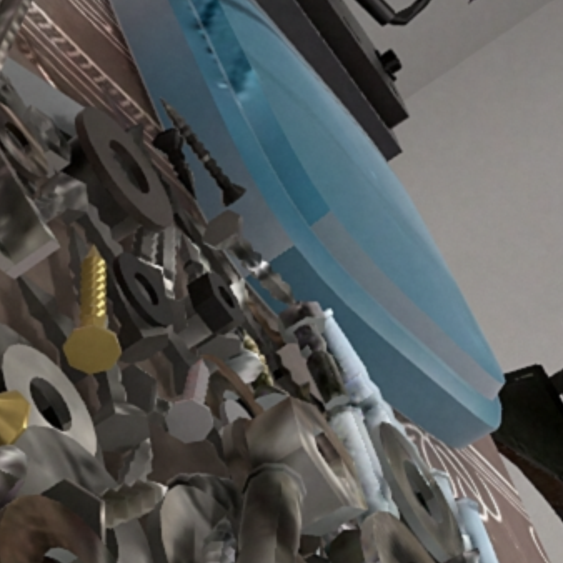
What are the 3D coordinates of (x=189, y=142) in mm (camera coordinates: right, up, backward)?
(-16, 24, -206)

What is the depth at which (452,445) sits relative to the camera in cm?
32.1

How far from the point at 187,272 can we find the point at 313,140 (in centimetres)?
6.9

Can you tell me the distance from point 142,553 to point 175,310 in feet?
0.21

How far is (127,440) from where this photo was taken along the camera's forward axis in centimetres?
14.0

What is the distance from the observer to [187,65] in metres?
0.25

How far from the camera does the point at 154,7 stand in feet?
0.85

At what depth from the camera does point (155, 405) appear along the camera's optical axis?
0.15 m

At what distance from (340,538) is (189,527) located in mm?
39

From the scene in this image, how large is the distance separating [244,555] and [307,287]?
0.12 meters

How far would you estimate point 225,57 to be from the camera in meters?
0.25

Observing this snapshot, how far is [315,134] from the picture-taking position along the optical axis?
0.26m

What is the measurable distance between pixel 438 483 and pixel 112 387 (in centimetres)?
10.1

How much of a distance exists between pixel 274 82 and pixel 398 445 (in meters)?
0.09

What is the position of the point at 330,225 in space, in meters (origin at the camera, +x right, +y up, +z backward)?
(0.010, 0.011, -0.240)

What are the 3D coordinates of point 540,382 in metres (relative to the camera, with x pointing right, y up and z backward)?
(0.111, -0.043, -0.507)

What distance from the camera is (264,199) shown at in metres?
0.23

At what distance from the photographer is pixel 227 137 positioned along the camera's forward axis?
0.777ft
